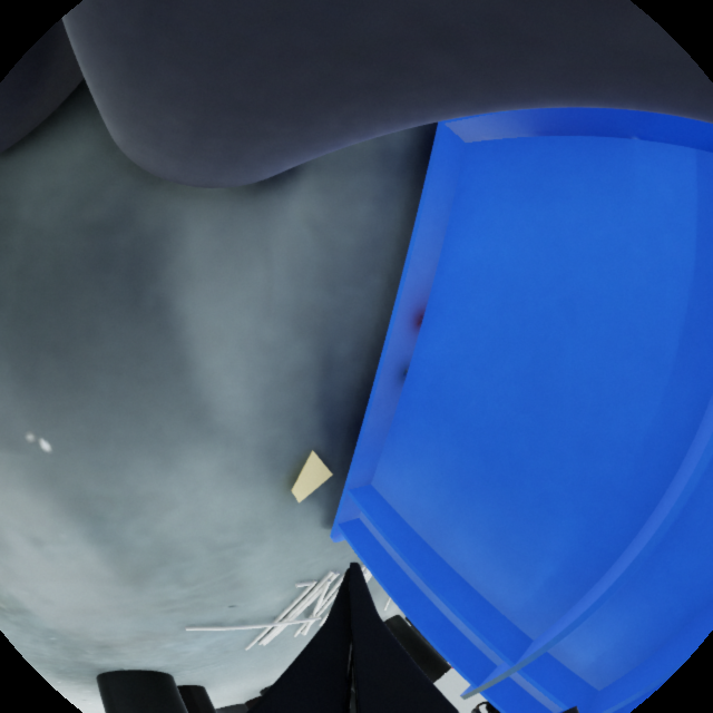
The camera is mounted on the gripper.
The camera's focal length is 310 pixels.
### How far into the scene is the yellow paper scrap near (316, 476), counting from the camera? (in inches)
6.3 in from the camera.

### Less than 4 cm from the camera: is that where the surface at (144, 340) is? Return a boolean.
False

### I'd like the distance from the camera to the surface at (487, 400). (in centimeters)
I'd estimate 11.9 cm.

